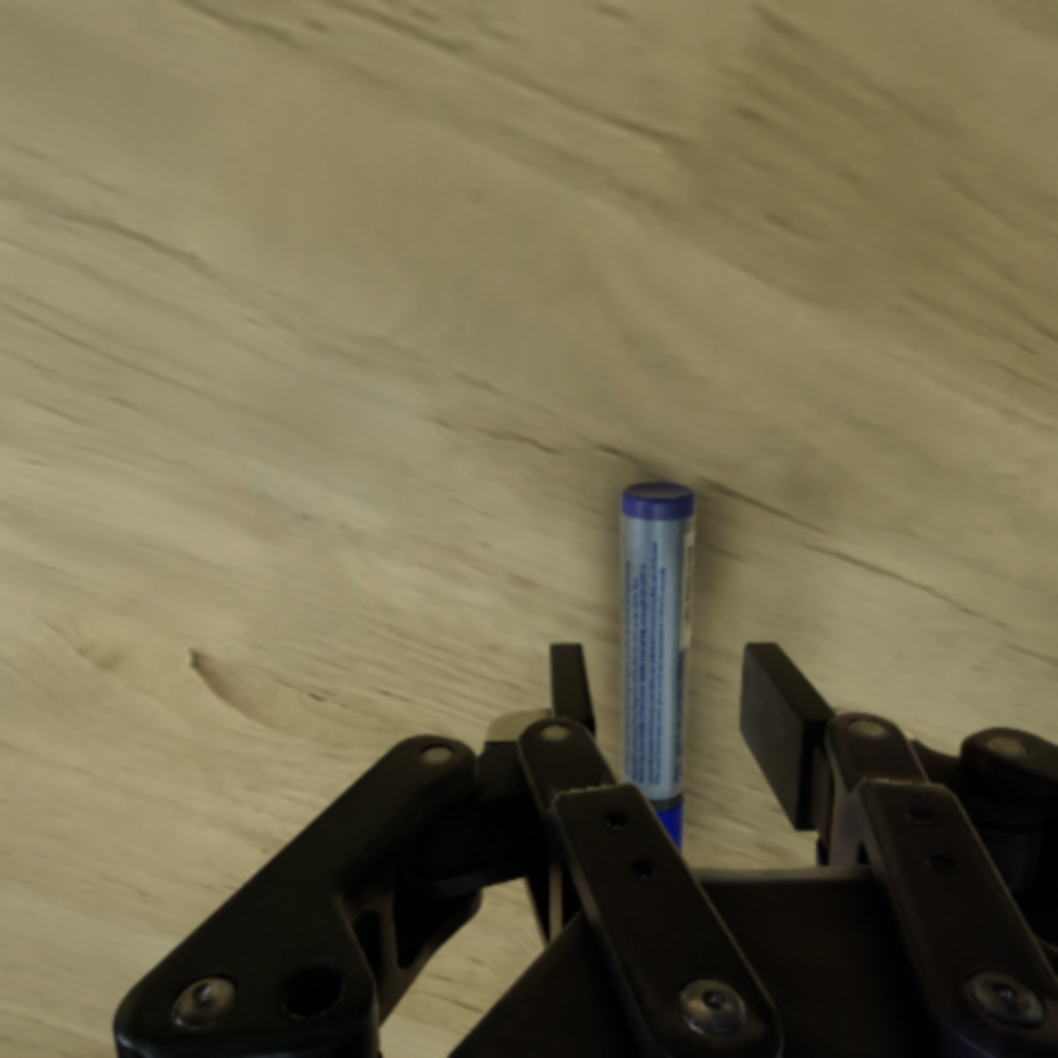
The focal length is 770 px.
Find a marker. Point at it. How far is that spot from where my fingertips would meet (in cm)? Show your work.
Where the fingertips would meet: pixel (661, 682), depth ≈ 17.0 cm
Marker: pixel (662, 701), depth ≈ 20.3 cm
Ahead = object depth - fingertip depth = 20.3 - 17.0 = 3.3 cm
Right of the fingertips ≈ 0.6 cm
Down from the fingertips ≈ 1.2 cm
Distance = √(ahead² + right² + down²) = √(3.3² + 0.6² + 1.2²) = 3.6 cm
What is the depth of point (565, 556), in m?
0.211
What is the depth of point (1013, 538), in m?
0.210
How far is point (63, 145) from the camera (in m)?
0.182
